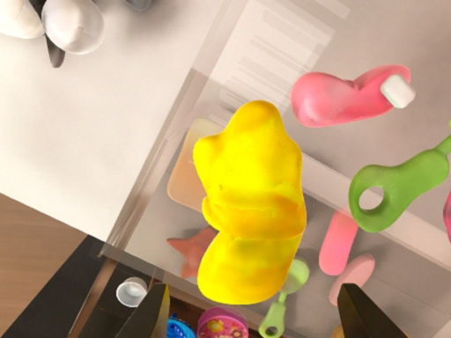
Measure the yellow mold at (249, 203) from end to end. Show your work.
Real size ≈ 8.3 cm
Edges: (246, 103), (253, 303)
Size in the image = sqrt((253 - 246)^2 + (303 - 103)^2) = 200 px
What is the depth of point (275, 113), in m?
0.109
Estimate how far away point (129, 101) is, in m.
0.239
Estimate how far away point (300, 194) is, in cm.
11.6
